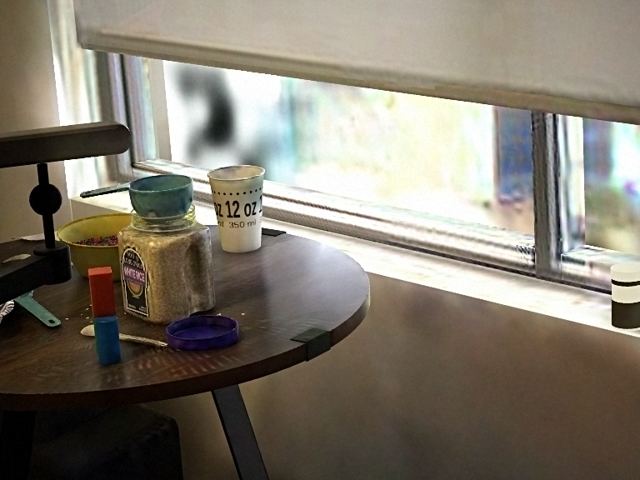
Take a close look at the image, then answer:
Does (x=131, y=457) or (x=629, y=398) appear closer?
(x=629, y=398)

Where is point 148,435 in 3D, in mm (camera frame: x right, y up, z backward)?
(-320, -365, -3268)

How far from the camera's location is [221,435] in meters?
3.73

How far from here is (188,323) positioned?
239.8cm

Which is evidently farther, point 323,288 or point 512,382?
point 512,382

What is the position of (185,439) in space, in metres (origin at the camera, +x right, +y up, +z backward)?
(-0.295, -0.437, -3.826)

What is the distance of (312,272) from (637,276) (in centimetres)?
56.3

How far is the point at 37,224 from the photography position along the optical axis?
4046 mm

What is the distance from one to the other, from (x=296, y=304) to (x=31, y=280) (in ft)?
2.78

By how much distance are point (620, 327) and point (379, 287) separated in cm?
55.2

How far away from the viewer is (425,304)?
3174 mm

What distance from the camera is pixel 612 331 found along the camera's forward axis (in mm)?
2869

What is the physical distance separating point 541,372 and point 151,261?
887 millimetres

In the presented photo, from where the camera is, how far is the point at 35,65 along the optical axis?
3.90 meters

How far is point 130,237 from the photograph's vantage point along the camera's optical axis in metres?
2.42

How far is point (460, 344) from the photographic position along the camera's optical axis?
3.13 meters
